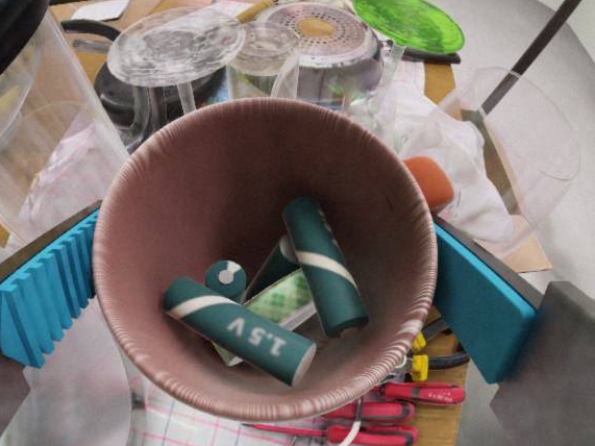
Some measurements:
Advance the TCP 100 millimeters along its approach direction: would it remain short of the red screwdriver @ x=386, y=439?
A. No
B. Yes
A.
What side-to-side motion aligns the claw with the red screwdriver @ x=386, y=439?
A. right: 101 millimeters
B. left: 101 millimeters
A.
Along the approach axis only, how far from the fingertips to the clear upturned stem glass @ x=149, y=41?
A. 51 millimeters
B. 84 millimeters
B.
